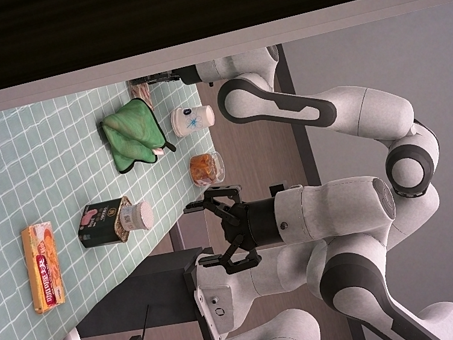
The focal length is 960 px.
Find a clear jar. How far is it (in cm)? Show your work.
Position in the image: (194, 165)
Edge pixels: (198, 155), (204, 185)
Size in pixels = √((204 - 198)² + (185 - 155)²) = 31 px
Physical size ≈ 8.1 cm
Distance = focal length × physical size / size in pixels = 960 × 8.1 / 31 = 250.8 cm
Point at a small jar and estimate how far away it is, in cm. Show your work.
Position in the image: (131, 215)
Edge pixels: (128, 206), (132, 230)
Size in pixels = √((132 - 128)² + (230 - 206)²) = 24 px
Physical size ≈ 4.7 cm
Distance = focal length × physical size / size in pixels = 960 × 4.7 / 24 = 188.0 cm
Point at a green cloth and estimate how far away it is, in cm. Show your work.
Position in the image: (131, 130)
Edge pixels: (119, 109), (149, 163)
Size in pixels = √((149 - 119)² + (163 - 109)²) = 62 px
Physical size ≈ 14.1 cm
Distance = focal length × physical size / size in pixels = 960 × 14.1 / 62 = 218.3 cm
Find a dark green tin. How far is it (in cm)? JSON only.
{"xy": [103, 216], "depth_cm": 187.3}
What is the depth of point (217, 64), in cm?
215.5
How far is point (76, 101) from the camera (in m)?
1.977
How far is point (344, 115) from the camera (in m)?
2.084
